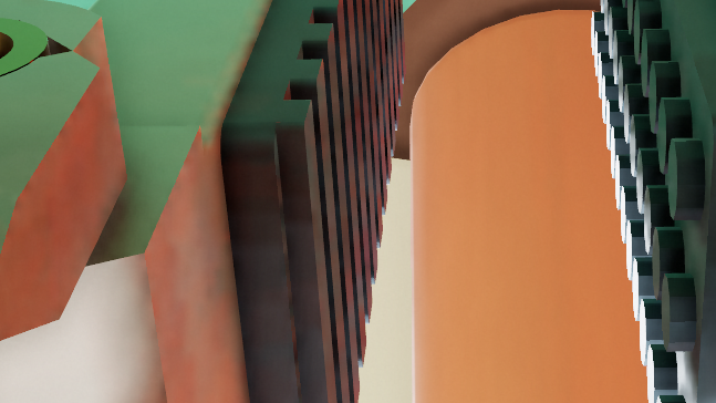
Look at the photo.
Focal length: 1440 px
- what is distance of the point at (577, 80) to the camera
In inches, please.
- roughly 6.7 inches
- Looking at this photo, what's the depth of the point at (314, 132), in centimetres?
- roughly 5.8 centimetres
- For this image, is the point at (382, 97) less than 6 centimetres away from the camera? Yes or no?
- no
